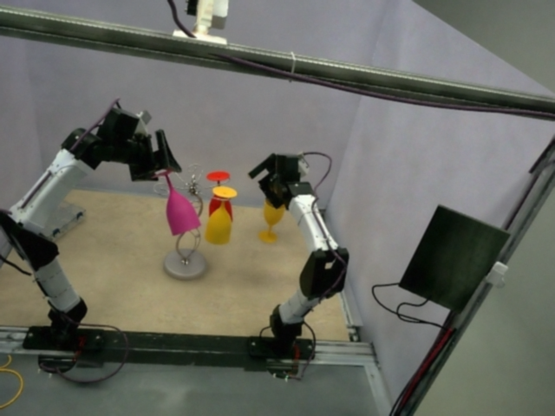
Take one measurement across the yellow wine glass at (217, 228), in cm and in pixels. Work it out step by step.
Physical size ≈ 12.9 cm
Edge pixels: (216, 244), (221, 203)
Size in pixels = √((221 − 216)² + (244 − 203)²) = 41 px
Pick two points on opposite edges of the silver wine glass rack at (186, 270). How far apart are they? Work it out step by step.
Physical size ≈ 13.0 cm
Edge pixels: (163, 261), (199, 253)
Size in pixels = √((199 − 163)² + (261 − 253)²) = 37 px
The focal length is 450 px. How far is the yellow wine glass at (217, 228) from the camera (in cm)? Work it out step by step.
Depth = focal length × physical size ÷ size in pixels = 450 × 12.9 ÷ 41 = 141.6 cm
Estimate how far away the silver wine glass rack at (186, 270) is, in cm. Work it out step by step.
Depth = focal length × physical size ÷ size in pixels = 450 × 13.0 ÷ 37 = 158.1 cm
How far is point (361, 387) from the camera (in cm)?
130.7
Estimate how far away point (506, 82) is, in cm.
91.7
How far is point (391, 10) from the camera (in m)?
1.542
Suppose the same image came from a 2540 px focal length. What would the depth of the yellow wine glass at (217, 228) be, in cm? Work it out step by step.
Depth = focal length × physical size ÷ size in pixels = 2540 × 12.9 ÷ 41 = 799.2 cm
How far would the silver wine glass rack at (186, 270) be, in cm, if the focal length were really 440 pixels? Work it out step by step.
Depth = focal length × physical size ÷ size in pixels = 440 × 13.0 ÷ 37 = 154.6 cm
